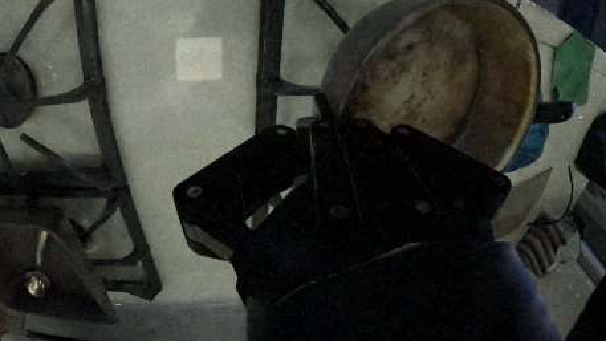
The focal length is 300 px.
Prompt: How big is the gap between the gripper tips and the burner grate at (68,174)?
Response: ~11.2 inches.

